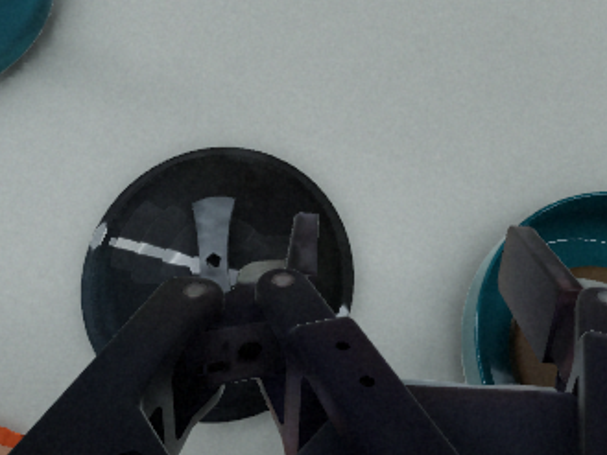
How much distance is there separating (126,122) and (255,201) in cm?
7.6

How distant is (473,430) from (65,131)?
0.731 feet

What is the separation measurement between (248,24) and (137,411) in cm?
22.1

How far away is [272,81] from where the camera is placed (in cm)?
25.1

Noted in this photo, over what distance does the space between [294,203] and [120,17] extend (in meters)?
0.14

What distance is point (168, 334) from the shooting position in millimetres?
98

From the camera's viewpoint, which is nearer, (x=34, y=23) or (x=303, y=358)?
(x=303, y=358)

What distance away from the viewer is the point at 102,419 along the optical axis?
0.08 metres

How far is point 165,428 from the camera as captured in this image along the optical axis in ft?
0.32

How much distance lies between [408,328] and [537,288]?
8.7cm

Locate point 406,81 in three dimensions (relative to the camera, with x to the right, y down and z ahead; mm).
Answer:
(49, -70, 251)

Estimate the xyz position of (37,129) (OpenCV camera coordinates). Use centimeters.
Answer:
(-12.2, -4.6, 24.5)

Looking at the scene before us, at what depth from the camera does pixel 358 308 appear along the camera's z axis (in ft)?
0.72

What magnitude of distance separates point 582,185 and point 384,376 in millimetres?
192

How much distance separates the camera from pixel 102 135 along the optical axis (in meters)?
0.24

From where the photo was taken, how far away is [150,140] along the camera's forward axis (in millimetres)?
243

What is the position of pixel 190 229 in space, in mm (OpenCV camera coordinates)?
(-46, 0, 220)

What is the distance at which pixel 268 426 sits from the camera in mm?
209

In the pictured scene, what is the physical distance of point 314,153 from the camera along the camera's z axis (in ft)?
0.79
